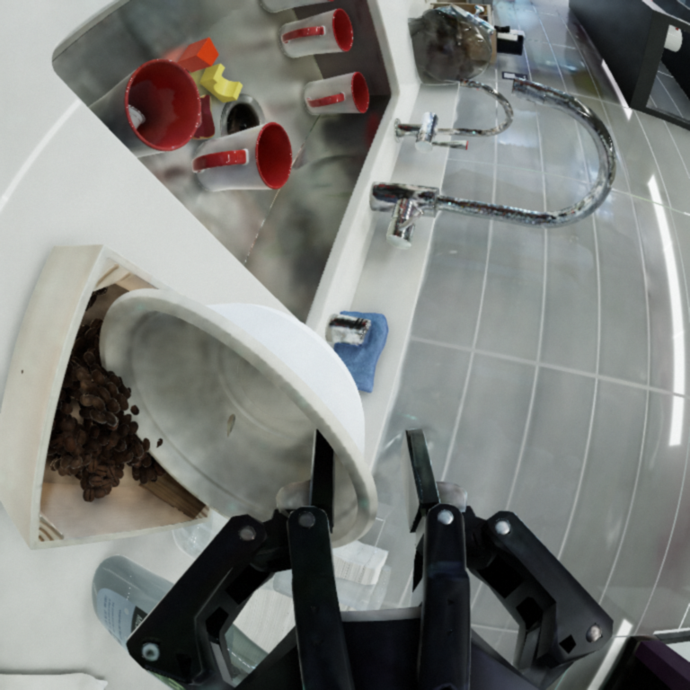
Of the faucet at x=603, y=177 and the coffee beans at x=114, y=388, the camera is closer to the coffee beans.
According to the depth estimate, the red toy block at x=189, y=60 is 11.4 inches from the camera.
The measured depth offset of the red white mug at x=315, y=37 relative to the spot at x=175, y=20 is 6.3 inches.
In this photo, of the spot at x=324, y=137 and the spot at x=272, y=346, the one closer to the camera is the spot at x=272, y=346.
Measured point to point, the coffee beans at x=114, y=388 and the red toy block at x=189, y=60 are 16.1 inches apart.
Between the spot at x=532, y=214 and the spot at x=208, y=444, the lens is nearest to the spot at x=208, y=444.
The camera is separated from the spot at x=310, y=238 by 20.1 inches.
